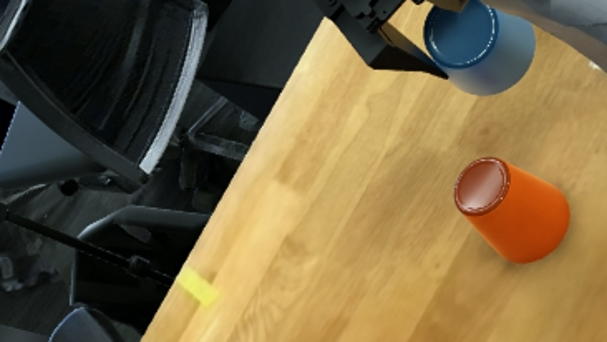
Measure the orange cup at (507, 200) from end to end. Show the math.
Physical span ~ 10.4 cm
Edges: (471, 164), (555, 248)
Apparent span = sqrt((555 - 471)**2 + (248 - 164)**2) = 119 px
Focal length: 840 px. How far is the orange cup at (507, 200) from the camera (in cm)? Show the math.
Depth = focal length * physical span / apparent span = 840 * 10.4 / 119 = 73.4 cm
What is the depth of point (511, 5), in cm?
25.6
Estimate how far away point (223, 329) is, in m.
0.97
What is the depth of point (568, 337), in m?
0.68
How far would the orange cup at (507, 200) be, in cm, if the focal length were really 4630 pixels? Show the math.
Depth = focal length * physical span / apparent span = 4630 * 10.4 / 119 = 404.6 cm
